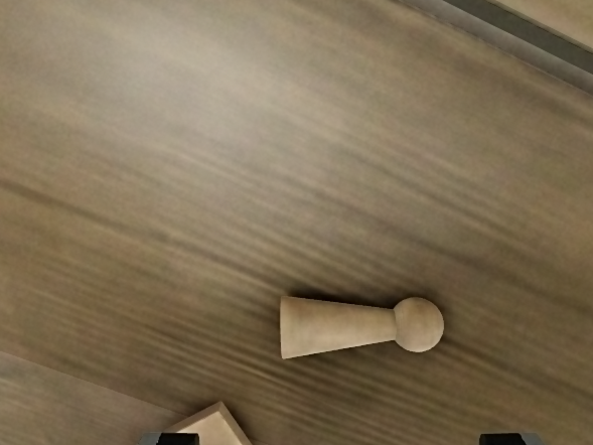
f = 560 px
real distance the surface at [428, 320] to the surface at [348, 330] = 29 mm
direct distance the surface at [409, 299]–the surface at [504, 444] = 73 mm
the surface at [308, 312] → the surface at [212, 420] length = 66 mm
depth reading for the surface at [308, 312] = 203 mm
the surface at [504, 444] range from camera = 143 mm
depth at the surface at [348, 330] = 202 mm
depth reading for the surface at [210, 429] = 228 mm
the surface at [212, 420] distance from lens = 227 mm
